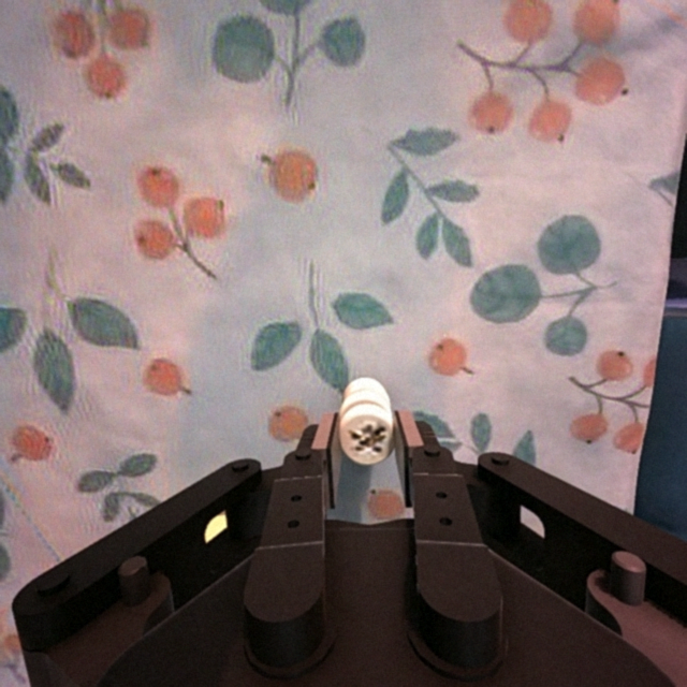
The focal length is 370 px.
Looking through the camera, pixel x=549, y=433 is about 0.21m away.
The vector from pixel x=595, y=43 to pixel x=52, y=373 has a length of 0.33m.
Pixel x=117, y=563 appears at a camera distance of 0.07m.
The estimated depth of pixel x=595, y=43 from the camera is 0.17m.
Of pixel x=347, y=565 and pixel x=113, y=319, the one farther from the camera is pixel x=113, y=319.
Weighing pixel x=52, y=373 against pixel x=546, y=247 for camera distance, the nearer is pixel x=546, y=247.
